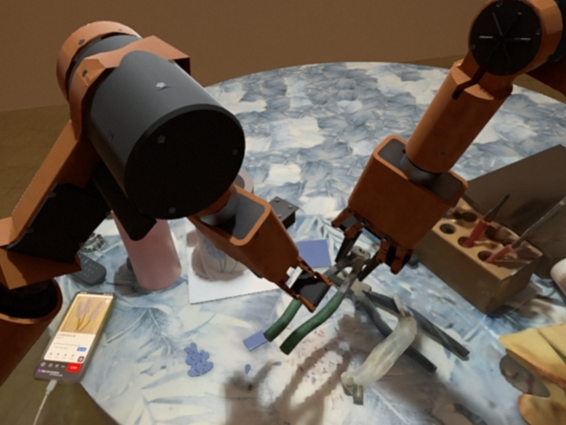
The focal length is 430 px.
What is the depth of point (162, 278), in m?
0.70
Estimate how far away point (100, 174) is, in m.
0.19
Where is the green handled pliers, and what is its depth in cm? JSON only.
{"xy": [358, 264], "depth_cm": 53.7}
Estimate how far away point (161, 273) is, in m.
0.69
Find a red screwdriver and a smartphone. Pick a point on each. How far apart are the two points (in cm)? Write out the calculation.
Red screwdriver: pixel (475, 235), depth ≈ 61.0 cm
Smartphone: pixel (62, 356), depth ≈ 63.5 cm
Difference across the image ≈ 62.9 cm
Depth difference = 63.5 − 61.0 = 2.5 cm
Total distance = √(difference across the image² + depth difference²) = √(62.9² + 2.5²) = 62.9 cm
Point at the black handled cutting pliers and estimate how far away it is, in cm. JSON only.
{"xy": [360, 297], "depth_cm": 63.4}
